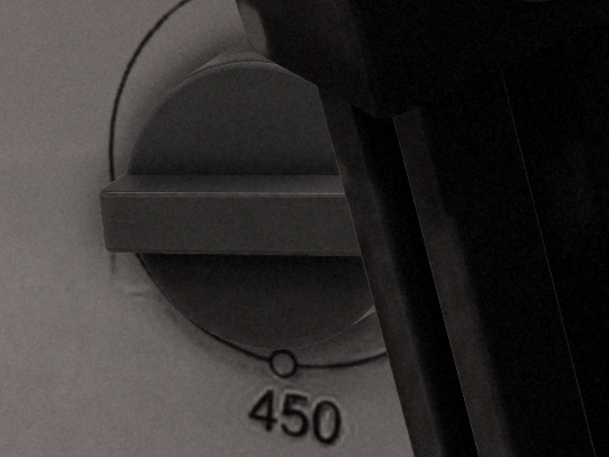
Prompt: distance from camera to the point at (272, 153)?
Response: 22.1 in

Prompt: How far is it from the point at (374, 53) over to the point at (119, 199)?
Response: 10.0 in

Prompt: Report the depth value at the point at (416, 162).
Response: 12.7 in

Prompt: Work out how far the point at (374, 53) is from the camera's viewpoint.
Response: 12.2 in

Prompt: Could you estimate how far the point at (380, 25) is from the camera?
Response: 12.2 in

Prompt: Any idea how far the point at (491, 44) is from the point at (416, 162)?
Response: 0.5 in

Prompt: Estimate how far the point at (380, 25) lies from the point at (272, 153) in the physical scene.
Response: 9.9 in

